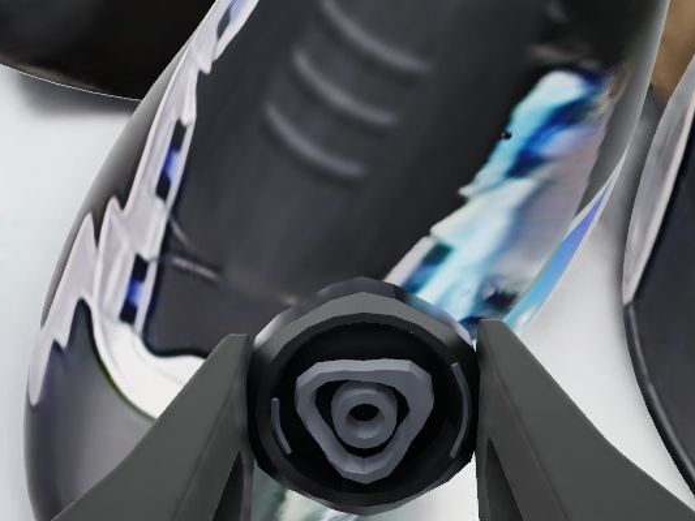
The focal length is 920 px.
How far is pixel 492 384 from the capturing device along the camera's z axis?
0.337ft

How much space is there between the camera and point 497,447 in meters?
0.100

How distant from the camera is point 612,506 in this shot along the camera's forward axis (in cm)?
7.4

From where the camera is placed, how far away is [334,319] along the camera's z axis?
0.363ft

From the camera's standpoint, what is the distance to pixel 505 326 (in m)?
0.112

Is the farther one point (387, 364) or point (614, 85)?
point (614, 85)

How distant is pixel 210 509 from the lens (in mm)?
92

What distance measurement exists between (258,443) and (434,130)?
109 millimetres

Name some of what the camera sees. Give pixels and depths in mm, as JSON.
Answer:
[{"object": "dial", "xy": [342, 361], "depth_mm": 113}]

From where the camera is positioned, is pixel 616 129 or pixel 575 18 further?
pixel 616 129

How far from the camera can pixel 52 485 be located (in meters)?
0.268

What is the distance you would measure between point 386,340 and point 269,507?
161mm

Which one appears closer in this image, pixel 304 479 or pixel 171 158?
pixel 304 479

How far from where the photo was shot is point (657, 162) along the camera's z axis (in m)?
0.283

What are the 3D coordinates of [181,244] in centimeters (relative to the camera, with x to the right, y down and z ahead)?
(-4.3, -0.4, 23.8)

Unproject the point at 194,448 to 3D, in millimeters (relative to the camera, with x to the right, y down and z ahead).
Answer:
(-15, 18, 89)

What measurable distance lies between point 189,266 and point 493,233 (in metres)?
0.078

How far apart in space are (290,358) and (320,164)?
10.4 centimetres
